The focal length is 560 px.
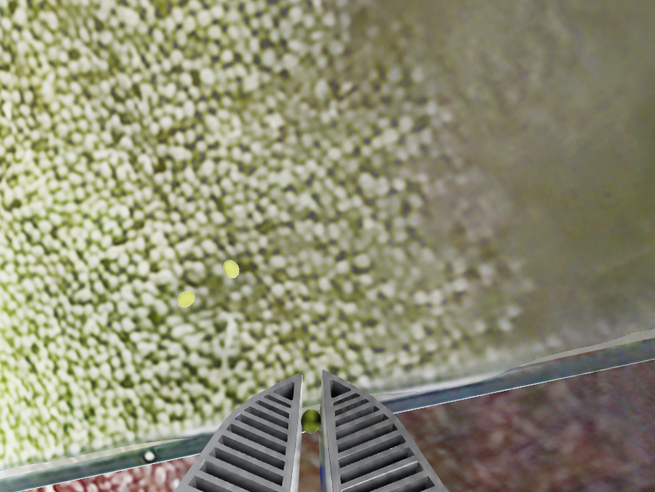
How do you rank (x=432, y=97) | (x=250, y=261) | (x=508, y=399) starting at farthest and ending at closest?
(x=508, y=399) > (x=250, y=261) > (x=432, y=97)

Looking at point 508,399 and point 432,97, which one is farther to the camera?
point 508,399

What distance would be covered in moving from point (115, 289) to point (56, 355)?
36 millimetres

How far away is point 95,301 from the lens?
184mm

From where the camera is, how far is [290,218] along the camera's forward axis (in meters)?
0.17

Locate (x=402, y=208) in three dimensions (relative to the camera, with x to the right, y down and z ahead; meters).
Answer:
(0.022, -0.011, 0.166)

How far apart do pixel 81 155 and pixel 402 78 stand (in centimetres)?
10.7

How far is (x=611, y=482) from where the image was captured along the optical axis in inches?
13.43

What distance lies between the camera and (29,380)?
0.20m

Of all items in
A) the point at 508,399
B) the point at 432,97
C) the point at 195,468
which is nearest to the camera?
the point at 195,468

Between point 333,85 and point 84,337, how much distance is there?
117mm

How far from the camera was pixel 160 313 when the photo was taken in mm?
181

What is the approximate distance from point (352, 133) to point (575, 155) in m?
0.06

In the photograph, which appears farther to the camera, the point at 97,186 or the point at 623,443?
the point at 623,443

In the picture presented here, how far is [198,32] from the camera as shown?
0.16 meters

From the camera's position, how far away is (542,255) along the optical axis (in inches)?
6.35

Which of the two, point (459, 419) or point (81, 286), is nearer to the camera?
point (81, 286)

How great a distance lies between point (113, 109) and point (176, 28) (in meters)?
0.03

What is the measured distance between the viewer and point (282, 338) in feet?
0.59

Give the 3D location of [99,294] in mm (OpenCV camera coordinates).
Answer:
(-76, 16, 184)

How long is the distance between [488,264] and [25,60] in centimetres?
15.9

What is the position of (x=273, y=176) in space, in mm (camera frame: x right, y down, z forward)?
(-16, -21, 169)

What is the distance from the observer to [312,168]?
167 millimetres
